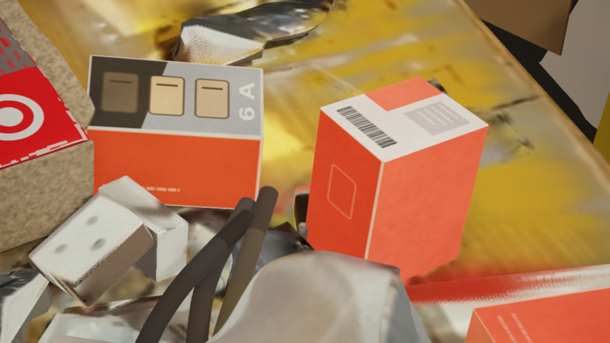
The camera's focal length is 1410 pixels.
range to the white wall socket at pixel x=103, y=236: 64.4 centimeters
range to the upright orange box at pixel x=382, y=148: 62.1 centimeters
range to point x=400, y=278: 44.9 centimeters
